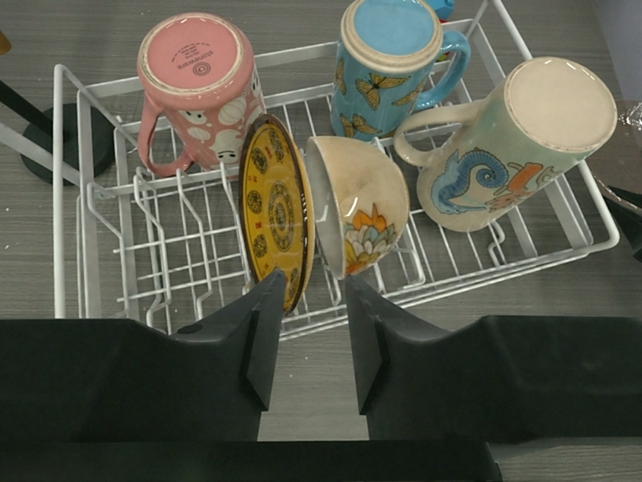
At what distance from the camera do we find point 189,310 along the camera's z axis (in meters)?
0.327

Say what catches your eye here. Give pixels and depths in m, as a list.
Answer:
- beige bowl (362,199): 0.189 m
- small dark yellow plate (275,205): 0.244 m
- pink mug (180,58): 0.219 m
- cream mug (559,119): 0.190 m
- white wire dish rack (83,104): 0.269 m

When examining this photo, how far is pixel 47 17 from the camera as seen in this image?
425 mm

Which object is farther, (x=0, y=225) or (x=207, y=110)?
(x=0, y=225)

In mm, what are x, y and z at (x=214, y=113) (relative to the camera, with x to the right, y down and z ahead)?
(-80, -96, 221)

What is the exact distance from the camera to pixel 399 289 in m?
0.278

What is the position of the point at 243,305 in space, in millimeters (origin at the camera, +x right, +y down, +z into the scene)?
(-25, 21, 95)

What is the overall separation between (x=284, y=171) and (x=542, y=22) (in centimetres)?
52.8

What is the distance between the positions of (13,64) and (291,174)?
486 mm

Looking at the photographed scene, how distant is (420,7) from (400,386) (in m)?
0.290

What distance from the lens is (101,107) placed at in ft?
0.945

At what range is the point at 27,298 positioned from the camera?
1.064 ft

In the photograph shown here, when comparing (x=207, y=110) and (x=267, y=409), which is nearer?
(x=267, y=409)

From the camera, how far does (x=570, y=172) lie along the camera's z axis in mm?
391

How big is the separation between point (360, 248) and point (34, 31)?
57.2cm

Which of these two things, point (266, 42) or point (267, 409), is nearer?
point (267, 409)

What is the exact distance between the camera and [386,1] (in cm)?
24.4

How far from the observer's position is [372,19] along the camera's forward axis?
0.791 ft
